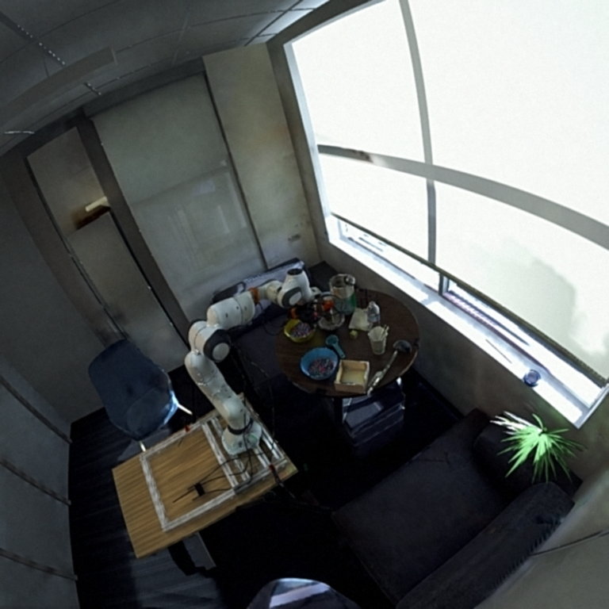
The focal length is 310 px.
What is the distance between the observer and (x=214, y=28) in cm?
120.7

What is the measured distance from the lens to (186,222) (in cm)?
244.7

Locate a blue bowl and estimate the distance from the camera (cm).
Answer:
(322, 354), 147.5 cm

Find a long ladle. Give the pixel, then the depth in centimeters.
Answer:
[401,344], 136.2 centimeters

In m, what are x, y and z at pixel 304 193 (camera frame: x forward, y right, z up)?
(2.794, 0.004, 1.061)

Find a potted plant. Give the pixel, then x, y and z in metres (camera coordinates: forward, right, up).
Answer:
(531, 441), at (1.009, 1.012, -0.609)

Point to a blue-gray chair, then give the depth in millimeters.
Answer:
(147, 390), 2565 millimeters

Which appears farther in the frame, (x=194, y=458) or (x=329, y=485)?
(x=329, y=485)

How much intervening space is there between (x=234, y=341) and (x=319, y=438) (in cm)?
118.4

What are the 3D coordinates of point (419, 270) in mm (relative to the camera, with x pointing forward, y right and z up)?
(2160, 850, 256)

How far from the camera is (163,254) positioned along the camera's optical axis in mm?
2483

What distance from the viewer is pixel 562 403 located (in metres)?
1.105

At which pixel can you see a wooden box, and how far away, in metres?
(354, 375), 1.372 metres

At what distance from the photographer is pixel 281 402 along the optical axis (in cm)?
255.2

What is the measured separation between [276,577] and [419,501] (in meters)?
1.060

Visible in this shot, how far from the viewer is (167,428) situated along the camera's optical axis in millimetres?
2537

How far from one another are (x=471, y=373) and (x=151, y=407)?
8.236ft

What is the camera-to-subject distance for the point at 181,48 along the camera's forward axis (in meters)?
1.380

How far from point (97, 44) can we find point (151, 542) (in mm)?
2327

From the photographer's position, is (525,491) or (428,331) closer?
(525,491)

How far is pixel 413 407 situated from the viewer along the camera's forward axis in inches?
87.47

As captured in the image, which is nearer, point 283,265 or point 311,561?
point 311,561
